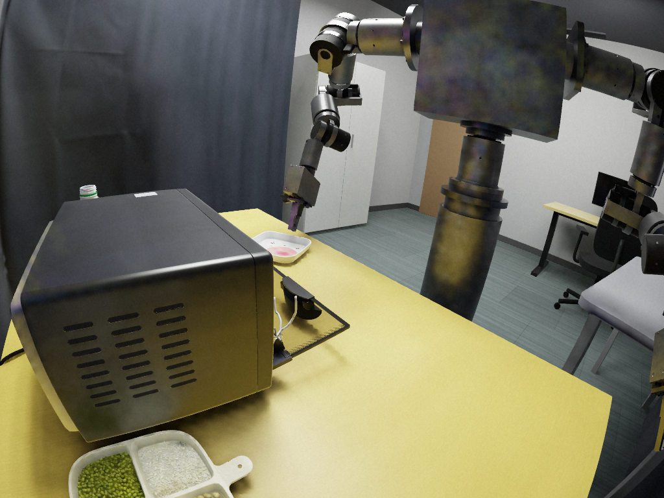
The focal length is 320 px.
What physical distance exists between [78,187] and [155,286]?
121.0 cm

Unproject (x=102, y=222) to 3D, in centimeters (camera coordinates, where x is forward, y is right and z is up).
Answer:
(31.6, -28.1, 3.3)

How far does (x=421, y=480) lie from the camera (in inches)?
10.31

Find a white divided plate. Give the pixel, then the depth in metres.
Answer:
(133, 447), 0.235 metres

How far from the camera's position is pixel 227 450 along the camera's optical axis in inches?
10.96

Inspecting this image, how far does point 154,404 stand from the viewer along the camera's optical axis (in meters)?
0.251

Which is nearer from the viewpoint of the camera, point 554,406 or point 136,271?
point 136,271

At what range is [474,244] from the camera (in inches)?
25.58

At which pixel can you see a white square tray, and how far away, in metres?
(292, 243), 0.854 metres

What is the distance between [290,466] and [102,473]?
19.7 centimetres

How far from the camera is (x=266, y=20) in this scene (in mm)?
1557

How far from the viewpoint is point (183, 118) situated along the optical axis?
51.92 inches

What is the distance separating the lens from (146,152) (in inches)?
47.46

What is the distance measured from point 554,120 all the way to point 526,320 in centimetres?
195.2

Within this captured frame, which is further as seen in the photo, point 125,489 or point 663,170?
point 663,170

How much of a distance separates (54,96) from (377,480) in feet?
4.766

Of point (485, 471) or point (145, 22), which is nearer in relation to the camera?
point (485, 471)

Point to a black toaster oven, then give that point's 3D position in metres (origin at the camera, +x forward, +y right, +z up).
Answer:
[96, 334], at (0.198, -0.188, -0.068)

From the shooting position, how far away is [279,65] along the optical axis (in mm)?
1789

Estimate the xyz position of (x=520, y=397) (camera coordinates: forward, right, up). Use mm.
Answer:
(374, 278, -219)
